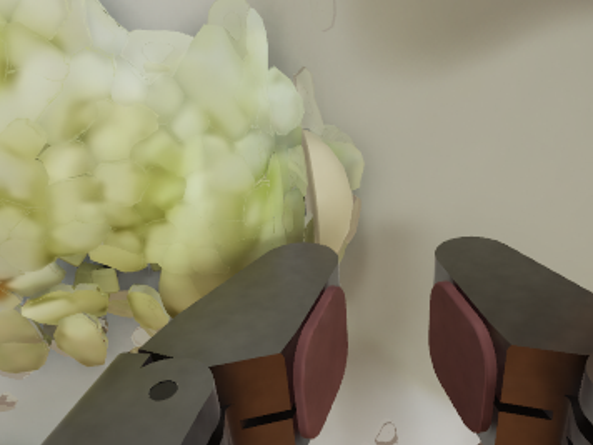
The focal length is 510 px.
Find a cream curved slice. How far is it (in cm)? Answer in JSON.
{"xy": [325, 195], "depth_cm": 15.8}
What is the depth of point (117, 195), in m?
0.137
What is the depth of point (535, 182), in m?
0.197
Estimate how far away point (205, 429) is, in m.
0.088
